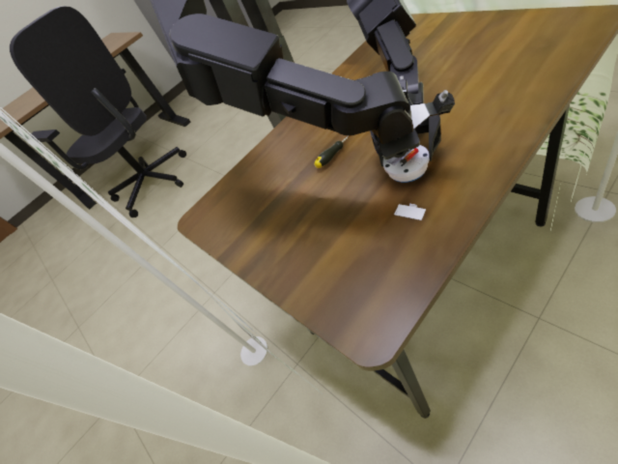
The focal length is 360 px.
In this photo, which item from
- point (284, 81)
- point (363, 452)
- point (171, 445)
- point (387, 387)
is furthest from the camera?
point (171, 445)

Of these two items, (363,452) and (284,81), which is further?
(363,452)

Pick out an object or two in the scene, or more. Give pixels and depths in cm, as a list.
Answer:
- white battery cover [405, 210]: 67.3 cm

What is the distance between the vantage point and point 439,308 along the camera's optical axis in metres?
1.30

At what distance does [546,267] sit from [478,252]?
222 mm

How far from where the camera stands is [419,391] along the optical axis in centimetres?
92.9

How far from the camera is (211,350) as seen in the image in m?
1.54

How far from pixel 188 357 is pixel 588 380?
56.55 inches

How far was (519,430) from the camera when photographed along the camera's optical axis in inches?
39.54

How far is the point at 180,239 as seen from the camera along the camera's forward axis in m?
2.10

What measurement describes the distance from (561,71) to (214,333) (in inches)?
58.87

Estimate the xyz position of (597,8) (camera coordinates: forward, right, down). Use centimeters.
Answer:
(84.5, 68.3, -52.9)

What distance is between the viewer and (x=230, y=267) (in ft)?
2.46

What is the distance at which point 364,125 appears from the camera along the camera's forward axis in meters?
0.55

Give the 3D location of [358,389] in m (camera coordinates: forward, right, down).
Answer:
(1.227, 0.171, 0.540)

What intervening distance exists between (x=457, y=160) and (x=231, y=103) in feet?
1.46

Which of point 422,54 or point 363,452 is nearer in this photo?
point 422,54

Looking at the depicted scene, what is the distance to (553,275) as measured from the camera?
1229mm
